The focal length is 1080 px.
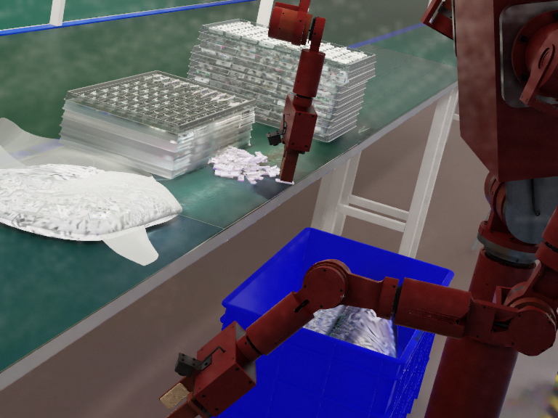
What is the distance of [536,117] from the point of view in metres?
1.661

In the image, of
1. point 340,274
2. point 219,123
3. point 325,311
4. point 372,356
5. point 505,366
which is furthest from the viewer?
point 325,311

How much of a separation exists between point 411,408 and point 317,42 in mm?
1391

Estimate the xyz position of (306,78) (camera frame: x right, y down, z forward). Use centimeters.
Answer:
(5.3, -24.8, 203.2)

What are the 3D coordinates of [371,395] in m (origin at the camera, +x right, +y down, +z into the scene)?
(0.213, 0.428, 2.468)

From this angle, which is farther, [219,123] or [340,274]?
[219,123]

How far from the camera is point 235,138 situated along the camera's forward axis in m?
2.249

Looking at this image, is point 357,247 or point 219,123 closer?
point 219,123

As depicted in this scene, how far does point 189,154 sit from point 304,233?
1.115 m

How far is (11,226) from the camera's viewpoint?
160.5 centimetres

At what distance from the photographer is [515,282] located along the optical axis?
72.90 inches

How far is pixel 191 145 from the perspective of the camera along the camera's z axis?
2.033 m

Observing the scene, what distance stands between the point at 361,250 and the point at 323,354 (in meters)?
0.699

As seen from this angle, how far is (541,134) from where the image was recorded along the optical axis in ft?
5.482

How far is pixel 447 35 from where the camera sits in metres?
2.104

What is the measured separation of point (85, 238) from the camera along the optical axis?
1608mm

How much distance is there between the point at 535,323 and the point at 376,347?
1.325m
